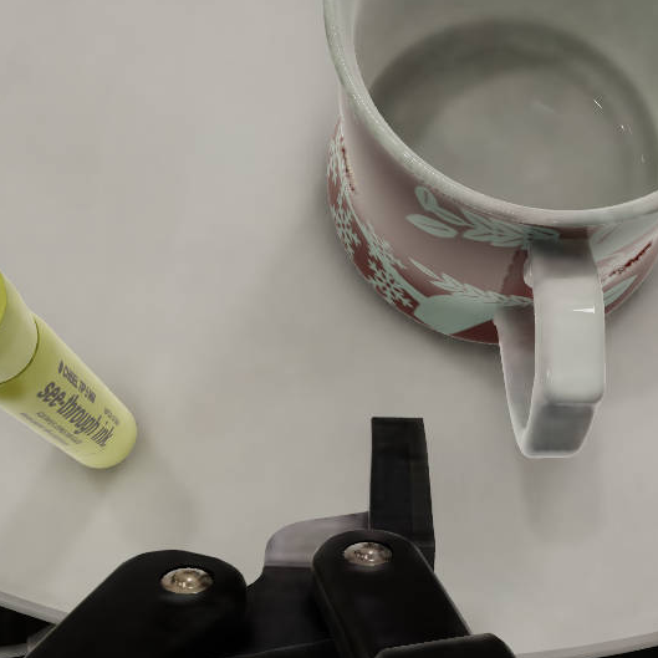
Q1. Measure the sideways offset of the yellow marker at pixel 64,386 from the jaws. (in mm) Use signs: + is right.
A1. -85

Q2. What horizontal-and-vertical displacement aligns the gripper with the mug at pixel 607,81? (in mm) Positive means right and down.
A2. [38, -39]

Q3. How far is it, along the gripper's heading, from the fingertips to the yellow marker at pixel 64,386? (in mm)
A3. 50

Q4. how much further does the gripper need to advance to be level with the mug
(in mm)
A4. 157

